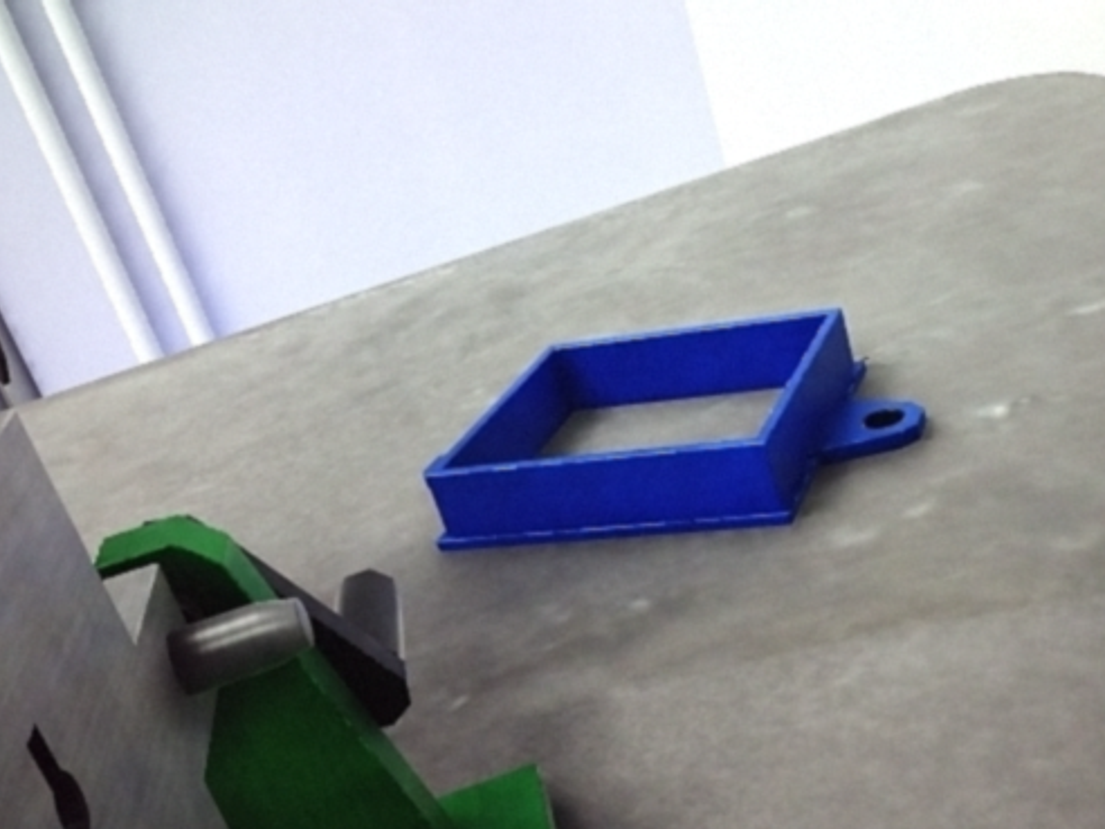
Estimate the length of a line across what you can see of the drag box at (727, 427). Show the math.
Actual size: about 15.6 cm
Opposite edges: (429, 466), (913, 403)
Size in the image = sqrt((913 - 429)^2 + (466 - 403)^2) = 488 px
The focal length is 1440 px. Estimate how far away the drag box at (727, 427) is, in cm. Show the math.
Depth = focal length * actual size / size in the image = 1440 * 15.6 / 488 = 46.0 cm
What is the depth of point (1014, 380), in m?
0.474
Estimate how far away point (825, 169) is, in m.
0.774
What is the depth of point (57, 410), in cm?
71.7
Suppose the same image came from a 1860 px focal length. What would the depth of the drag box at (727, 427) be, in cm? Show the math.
Depth = focal length * actual size / size in the image = 1860 * 15.6 / 488 = 59.5 cm
